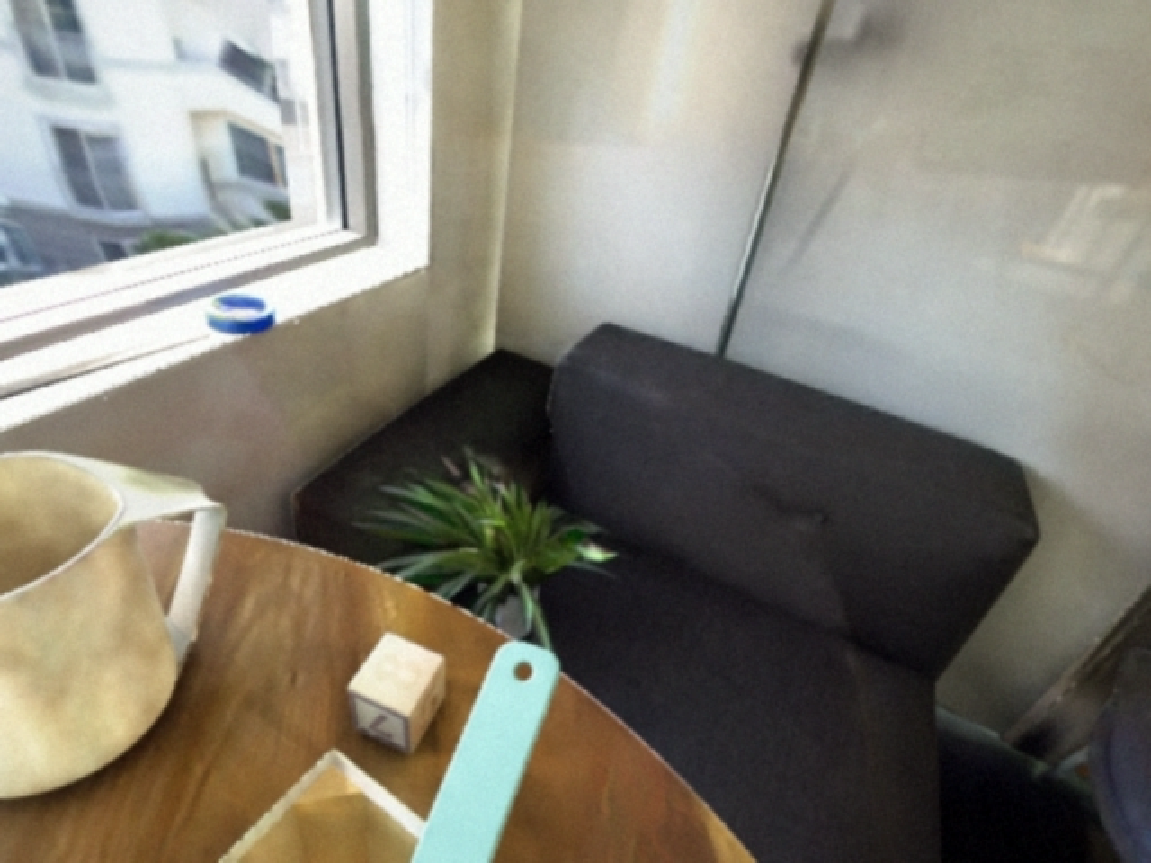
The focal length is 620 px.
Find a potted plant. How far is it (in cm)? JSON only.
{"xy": [502, 563], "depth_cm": 100.3}
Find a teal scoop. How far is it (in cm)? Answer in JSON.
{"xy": [502, 729], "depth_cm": 19.4}
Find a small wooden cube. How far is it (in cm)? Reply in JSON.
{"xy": [394, 716], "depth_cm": 24.8}
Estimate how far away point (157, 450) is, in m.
0.86
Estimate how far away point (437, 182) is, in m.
1.20
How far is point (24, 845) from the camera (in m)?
0.22
